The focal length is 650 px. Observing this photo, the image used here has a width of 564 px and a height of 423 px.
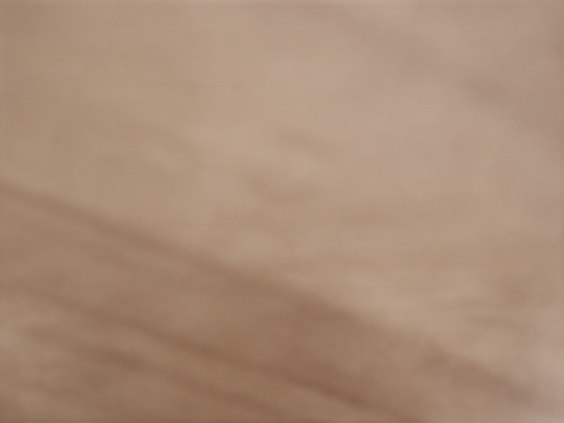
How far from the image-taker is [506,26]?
0.234 ft

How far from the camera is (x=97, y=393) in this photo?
10.0 centimetres

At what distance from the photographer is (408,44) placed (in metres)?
0.07

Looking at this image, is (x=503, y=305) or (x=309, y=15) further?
(x=503, y=305)

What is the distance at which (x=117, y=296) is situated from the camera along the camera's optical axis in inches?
3.53

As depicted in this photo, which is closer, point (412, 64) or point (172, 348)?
point (412, 64)

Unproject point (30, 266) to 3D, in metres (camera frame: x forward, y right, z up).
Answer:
(0.087, -0.033, -0.007)

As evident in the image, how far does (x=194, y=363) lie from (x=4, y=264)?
1.19 inches

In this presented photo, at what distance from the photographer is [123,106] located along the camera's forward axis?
75 millimetres

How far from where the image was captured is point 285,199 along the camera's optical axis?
0.08 meters

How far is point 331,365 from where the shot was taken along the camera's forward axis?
9.8cm

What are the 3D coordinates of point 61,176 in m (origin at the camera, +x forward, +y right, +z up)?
(0.080, -0.027, 0.004)

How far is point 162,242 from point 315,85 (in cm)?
2.9

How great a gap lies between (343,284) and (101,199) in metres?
0.03

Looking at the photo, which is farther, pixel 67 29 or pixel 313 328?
pixel 313 328

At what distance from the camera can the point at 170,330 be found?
0.09 metres

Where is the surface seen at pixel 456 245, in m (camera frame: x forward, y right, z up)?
(0.087, 0.023, -0.005)

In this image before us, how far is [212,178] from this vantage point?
8.0 cm

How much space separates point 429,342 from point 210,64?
52mm
